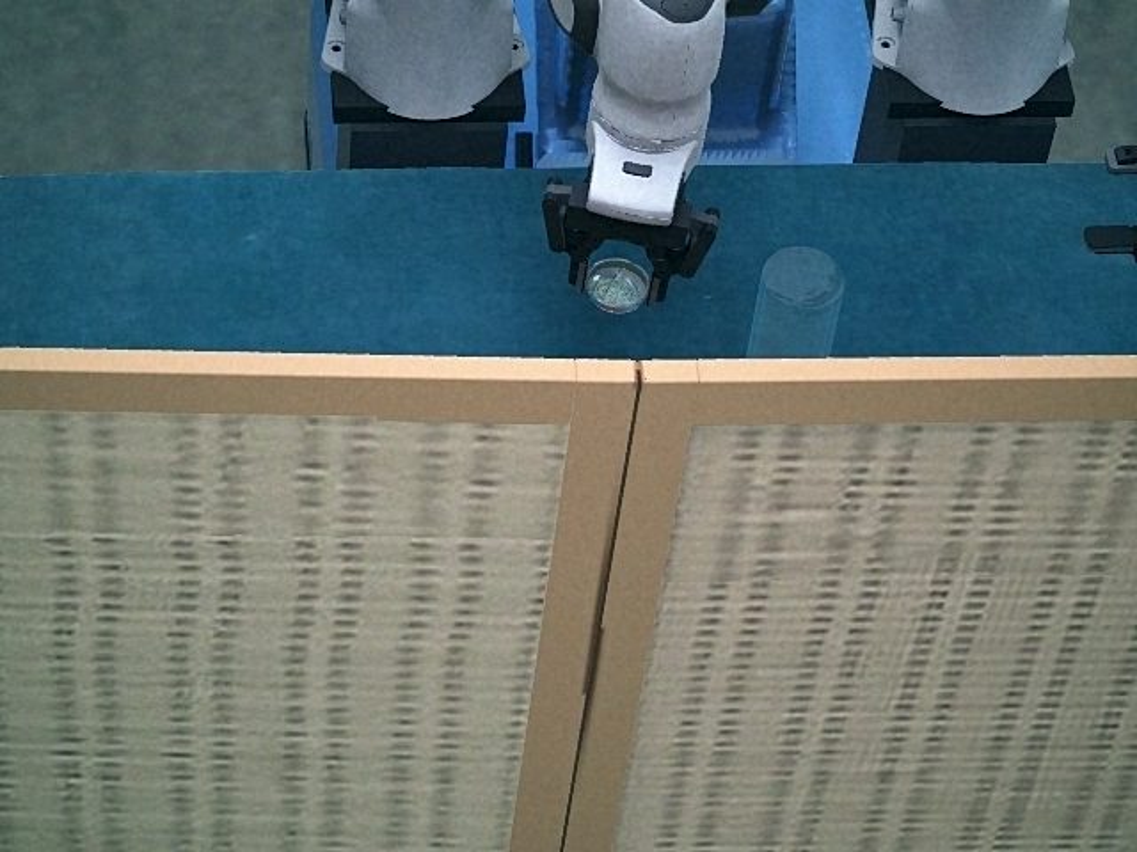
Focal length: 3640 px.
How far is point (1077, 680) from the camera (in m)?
2.073
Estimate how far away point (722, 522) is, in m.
1.927
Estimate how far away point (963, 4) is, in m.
3.206
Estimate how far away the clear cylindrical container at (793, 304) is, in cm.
289.4
